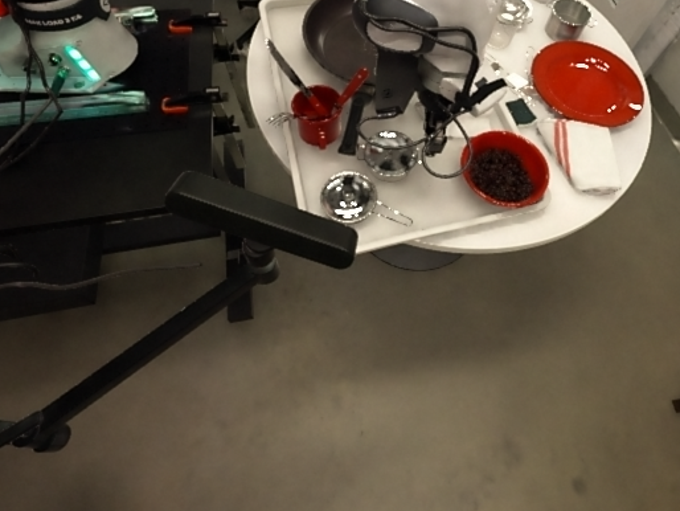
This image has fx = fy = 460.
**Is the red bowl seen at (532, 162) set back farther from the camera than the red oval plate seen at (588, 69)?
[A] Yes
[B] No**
B

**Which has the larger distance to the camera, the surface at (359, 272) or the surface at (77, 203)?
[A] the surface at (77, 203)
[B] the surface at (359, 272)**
B

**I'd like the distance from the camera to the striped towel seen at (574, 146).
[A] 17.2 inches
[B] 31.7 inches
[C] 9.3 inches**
B

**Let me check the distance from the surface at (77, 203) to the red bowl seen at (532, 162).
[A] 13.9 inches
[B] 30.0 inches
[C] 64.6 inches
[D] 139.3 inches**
B

